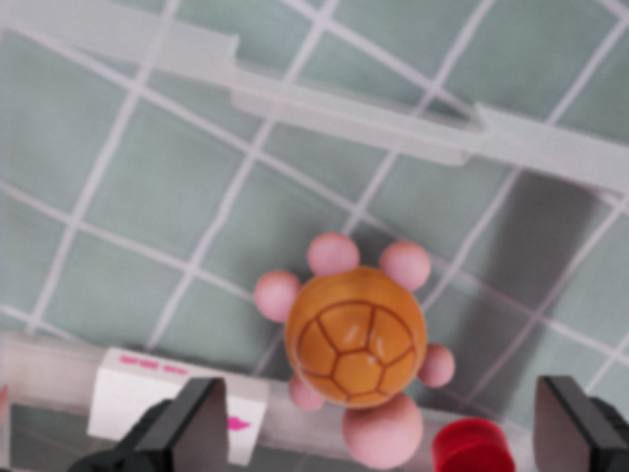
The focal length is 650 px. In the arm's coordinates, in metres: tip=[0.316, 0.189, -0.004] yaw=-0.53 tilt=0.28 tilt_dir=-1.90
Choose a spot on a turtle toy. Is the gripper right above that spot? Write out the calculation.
Turtle toy: at (327, 319)
Where the gripper would land: (370, 292)
Error right in the picture ≈ -0.014 m
Error up in the picture ≈ -0.004 m
Picture right, in the arm's axes = (cos(yaw), sin(yaw)) = (cos(-0.53), sin(-0.53)) = (0.863, -0.506)
Picture up, in the arm's axes = (-sin(yaw), cos(yaw)) = (0.506, 0.863)
Move = error right × picture right + error up × picture up = -0.014 × (0.863, -0.506) + (-0.004) × (0.506, 0.863) = (-0.014, 0.004) m
Target = tip + move = (0.316, 0.189) + (-0.014, 0.004) = (0.302, 0.193) m
Length of the move = √((-0.014)² + 0.004²) = 0.015 m
Lined up (within 0.02 m)? 0.015 < 0.02, so yes
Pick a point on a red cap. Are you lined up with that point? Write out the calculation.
Red cap: at (484, 461)
Where the gripper would land: (370, 292)
Error right in the picture ≈ 0.044 m
Error up in the picture ≈ -0.088 m
Picture right, in the arm's axes = (cos(yaw), sin(yaw)) = (cos(-0.53), sin(-0.53)) = (0.863, -0.506)
Picture up, in the arm's axes = (-sin(yaw), cos(yaw)) = (0.506, 0.863)
Move = error right × picture right + error up × picture up = 0.044 × (0.863, -0.506) + (-0.088) × (0.506, 0.863) = (-0.007, -0.098) m
Target = tip + move = (0.316, 0.189) + (-0.007, -0.098) = (0.309, 0.091) m
Length of the move = √((-0.007)² + (-0.098)²) = 0.098 m
Lined up (within 0.02 m)? 0.098 ≥ 0.02, so no
